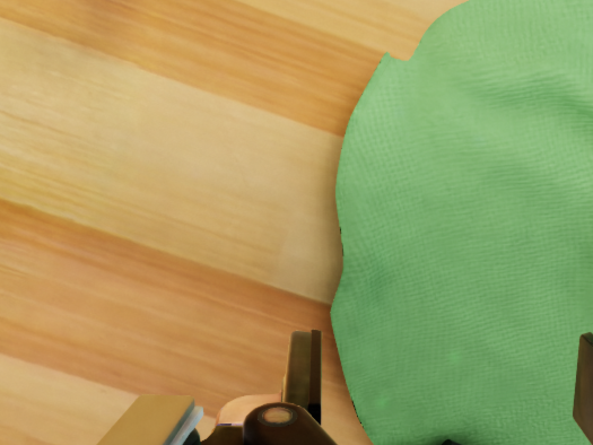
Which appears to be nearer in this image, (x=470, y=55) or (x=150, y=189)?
(x=470, y=55)

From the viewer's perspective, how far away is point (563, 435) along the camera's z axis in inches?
10.23

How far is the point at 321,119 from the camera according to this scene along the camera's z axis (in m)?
0.228

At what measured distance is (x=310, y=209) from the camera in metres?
0.238

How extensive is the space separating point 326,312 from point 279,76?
0.284 feet

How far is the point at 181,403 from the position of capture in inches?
4.41

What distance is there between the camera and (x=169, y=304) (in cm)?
25.1

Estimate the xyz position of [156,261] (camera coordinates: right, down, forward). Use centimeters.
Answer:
(-5.0, 1.4, 24.6)

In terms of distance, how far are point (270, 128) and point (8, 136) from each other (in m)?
0.089

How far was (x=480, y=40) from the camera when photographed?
214mm

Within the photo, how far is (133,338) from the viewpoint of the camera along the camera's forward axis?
0.256 meters

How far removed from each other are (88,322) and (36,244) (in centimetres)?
3.4

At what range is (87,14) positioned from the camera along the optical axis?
221mm

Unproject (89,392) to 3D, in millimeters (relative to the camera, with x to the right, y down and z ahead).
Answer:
(-79, 65, 264)

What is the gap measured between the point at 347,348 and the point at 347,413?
0.036 m

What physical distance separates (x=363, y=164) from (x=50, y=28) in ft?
0.365

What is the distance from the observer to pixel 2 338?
10.17 inches

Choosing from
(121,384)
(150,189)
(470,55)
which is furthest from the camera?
(121,384)

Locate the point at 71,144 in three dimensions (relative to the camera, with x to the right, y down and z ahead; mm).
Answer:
(-77, -27, 234)

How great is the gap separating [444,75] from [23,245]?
158 mm

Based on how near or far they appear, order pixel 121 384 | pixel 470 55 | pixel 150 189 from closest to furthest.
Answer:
pixel 470 55 < pixel 150 189 < pixel 121 384

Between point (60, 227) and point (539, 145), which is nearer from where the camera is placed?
point (539, 145)
